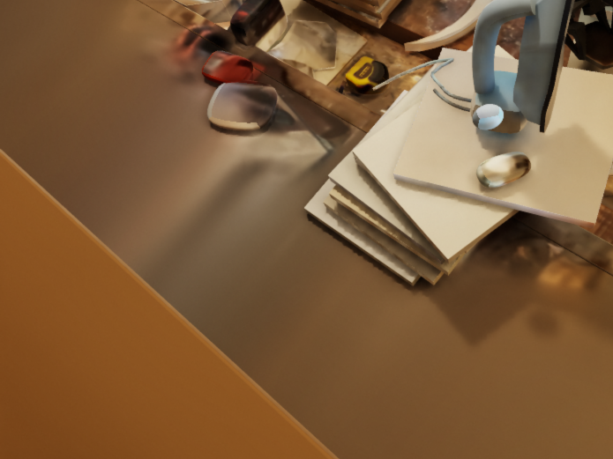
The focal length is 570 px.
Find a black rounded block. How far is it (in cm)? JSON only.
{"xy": [268, 25], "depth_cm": 126.0}
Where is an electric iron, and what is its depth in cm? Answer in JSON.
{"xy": [534, 95], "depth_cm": 72.3}
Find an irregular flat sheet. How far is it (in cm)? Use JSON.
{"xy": [307, 44], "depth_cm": 125.4}
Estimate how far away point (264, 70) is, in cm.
121.9
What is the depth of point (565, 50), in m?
1.067
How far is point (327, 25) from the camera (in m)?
1.275
